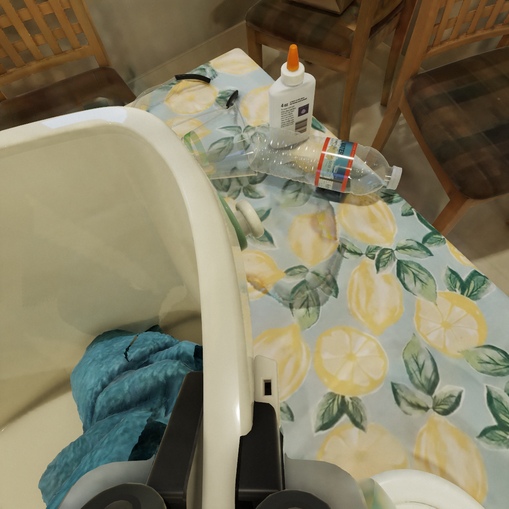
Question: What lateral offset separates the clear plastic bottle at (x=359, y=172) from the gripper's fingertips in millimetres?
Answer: From here, 134 mm to the right.

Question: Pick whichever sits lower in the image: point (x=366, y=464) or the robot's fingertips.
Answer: Point (x=366, y=464) is lower in the image.

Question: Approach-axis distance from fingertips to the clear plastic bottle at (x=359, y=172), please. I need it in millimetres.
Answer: About 372 mm, forward only.

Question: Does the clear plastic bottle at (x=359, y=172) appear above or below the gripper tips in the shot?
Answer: In the shot, the clear plastic bottle at (x=359, y=172) is above the gripper tips.

